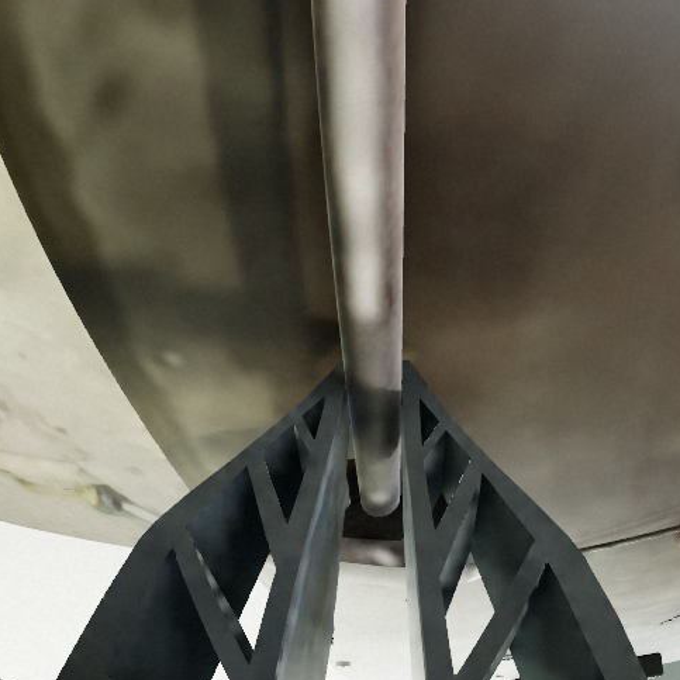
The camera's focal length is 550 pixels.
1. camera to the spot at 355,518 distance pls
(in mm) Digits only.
98
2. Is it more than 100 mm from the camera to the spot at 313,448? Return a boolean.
False
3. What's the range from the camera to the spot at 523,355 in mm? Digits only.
93
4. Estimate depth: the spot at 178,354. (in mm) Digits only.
100
